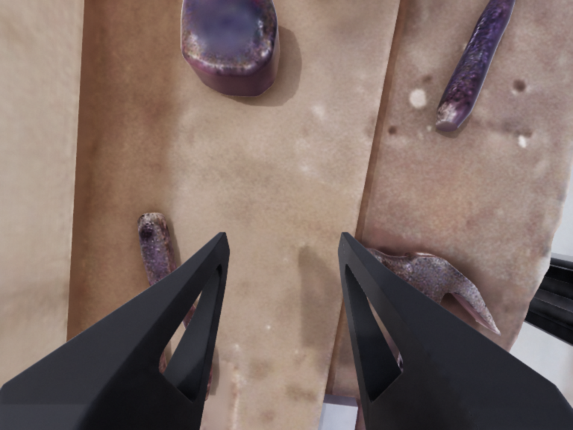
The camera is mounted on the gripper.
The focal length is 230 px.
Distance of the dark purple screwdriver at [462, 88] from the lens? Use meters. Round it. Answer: ~0.18 meters
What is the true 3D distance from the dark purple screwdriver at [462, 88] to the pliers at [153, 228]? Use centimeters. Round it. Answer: ~26 centimeters
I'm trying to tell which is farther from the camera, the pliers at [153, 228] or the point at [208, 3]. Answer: The pliers at [153, 228]
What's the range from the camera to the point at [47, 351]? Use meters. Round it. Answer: ~0.16 meters
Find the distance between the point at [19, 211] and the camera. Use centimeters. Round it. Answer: ~14 centimeters
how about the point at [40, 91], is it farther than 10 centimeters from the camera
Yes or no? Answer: Yes
